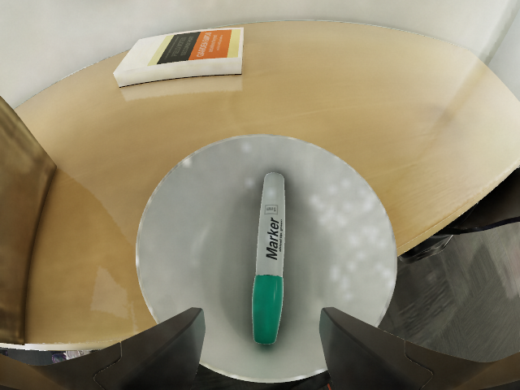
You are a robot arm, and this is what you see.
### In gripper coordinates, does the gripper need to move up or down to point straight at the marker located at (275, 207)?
up

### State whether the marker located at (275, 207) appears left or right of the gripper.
right

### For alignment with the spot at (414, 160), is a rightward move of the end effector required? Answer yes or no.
yes

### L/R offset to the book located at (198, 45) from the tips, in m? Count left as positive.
+0.102

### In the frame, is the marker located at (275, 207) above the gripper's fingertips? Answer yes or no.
yes

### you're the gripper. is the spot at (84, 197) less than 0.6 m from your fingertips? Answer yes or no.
yes

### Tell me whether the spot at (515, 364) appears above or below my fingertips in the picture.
below

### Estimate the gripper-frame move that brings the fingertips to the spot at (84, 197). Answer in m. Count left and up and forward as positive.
[+0.209, +0.034, +0.150]

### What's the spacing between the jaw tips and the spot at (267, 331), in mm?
82

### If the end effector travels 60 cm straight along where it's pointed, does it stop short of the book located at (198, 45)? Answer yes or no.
no

